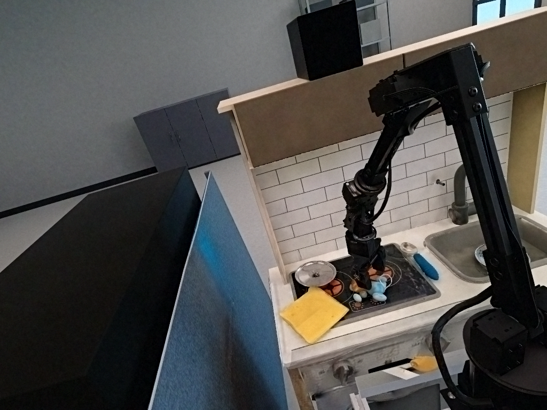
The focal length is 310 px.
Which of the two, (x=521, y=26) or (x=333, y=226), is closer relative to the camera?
(x=521, y=26)

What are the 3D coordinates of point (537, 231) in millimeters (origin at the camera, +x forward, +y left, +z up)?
(685, -589, -59)

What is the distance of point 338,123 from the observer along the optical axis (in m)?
0.545

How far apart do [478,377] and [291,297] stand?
1.336ft

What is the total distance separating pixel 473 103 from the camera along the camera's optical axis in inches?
10.49

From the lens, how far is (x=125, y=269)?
1.831ft

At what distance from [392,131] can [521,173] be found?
566 mm

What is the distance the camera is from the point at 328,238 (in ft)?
2.565

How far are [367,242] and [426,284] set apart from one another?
0.576 ft

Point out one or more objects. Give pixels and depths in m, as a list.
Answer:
- tap spout [458,194]: 0.727 m
- silver pot lid [311,274]: 0.723 m
- stove knob [340,371]: 0.568 m
- plush toy [376,294]: 0.607 m
- spoon [409,250]: 0.726 m
- yellow folded cloth [319,318]: 0.606 m

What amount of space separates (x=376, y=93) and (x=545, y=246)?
25.75 inches

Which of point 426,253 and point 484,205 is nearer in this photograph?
point 484,205

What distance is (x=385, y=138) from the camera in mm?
391

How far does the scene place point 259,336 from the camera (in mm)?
1103

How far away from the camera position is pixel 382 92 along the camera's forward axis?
0.299 meters

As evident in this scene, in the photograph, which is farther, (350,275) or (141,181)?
(141,181)

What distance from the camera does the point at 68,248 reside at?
0.716 m

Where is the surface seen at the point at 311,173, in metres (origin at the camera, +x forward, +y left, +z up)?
(0.702, -0.086, 0.073)
